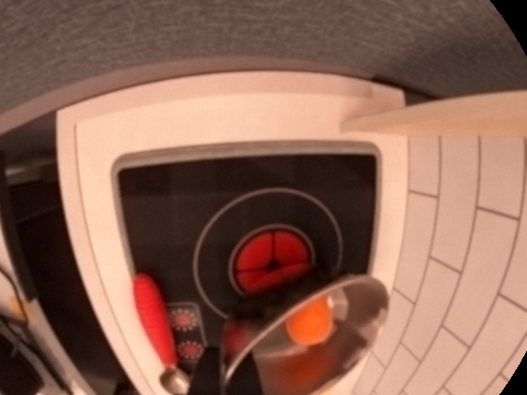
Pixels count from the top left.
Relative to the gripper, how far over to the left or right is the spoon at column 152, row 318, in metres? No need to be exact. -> left by 0.05
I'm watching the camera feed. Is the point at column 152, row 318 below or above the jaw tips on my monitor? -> Above
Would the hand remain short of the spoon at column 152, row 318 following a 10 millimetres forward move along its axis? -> Yes
